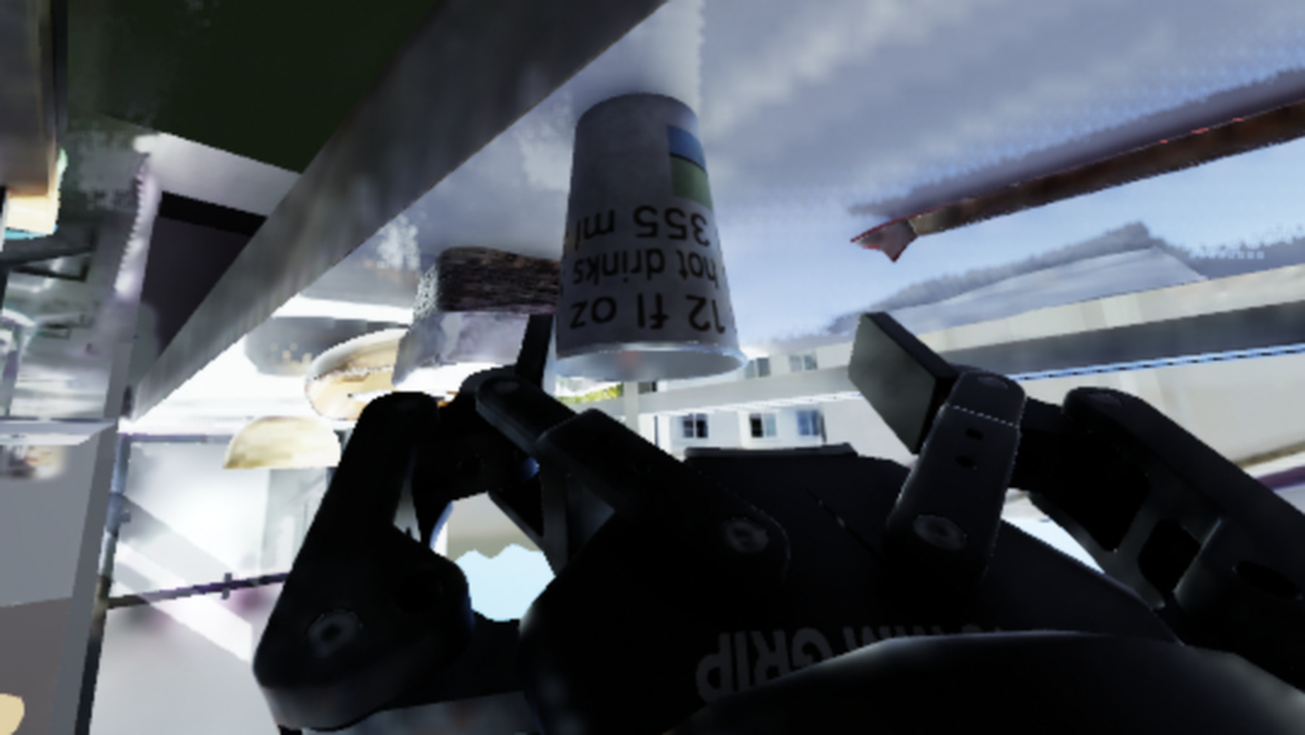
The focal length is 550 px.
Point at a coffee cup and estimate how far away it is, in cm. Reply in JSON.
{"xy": [653, 170], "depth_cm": 22.5}
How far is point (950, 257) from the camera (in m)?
0.45
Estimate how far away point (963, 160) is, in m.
0.30
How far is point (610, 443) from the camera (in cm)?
8.8
